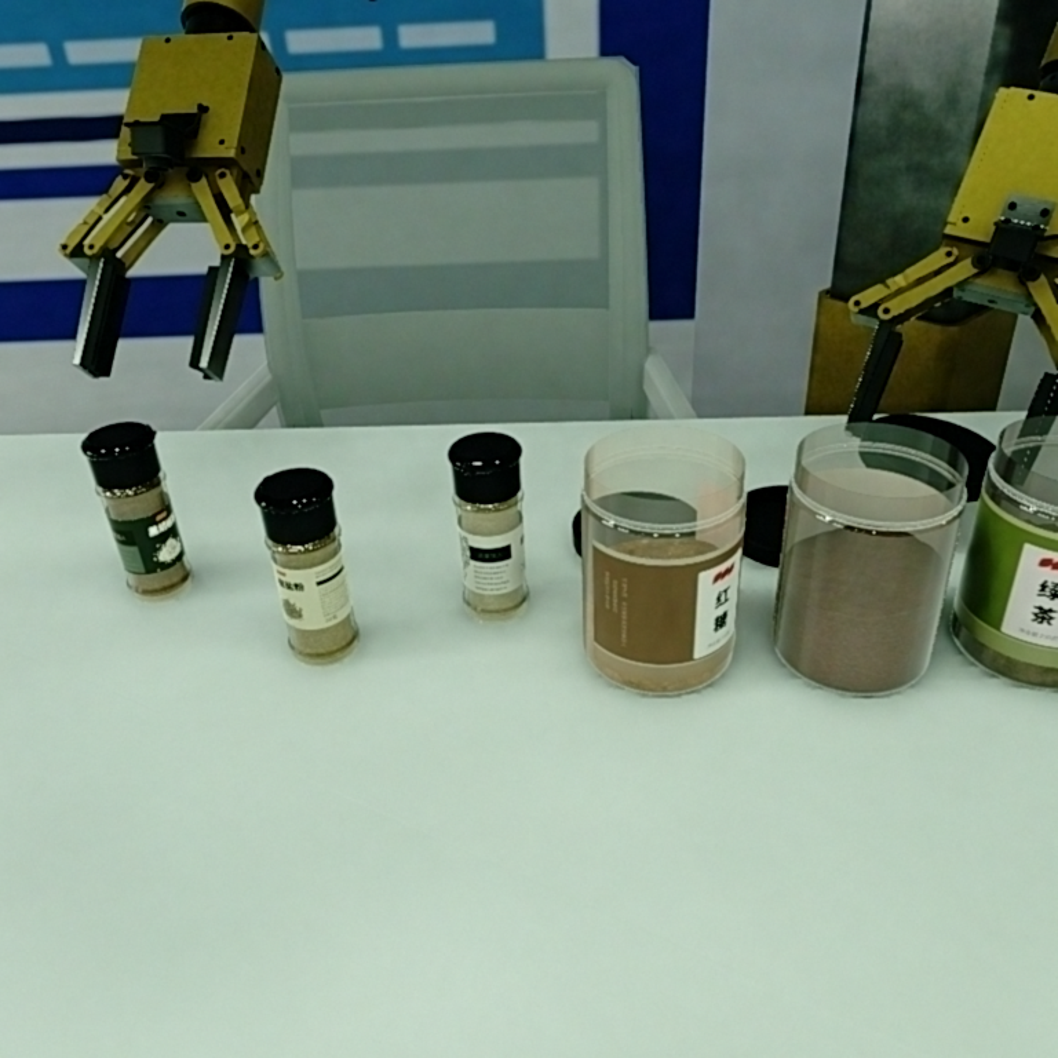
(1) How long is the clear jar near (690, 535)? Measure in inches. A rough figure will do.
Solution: 6
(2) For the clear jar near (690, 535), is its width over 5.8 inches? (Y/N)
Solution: N
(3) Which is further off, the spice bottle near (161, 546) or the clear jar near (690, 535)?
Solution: spice bottle
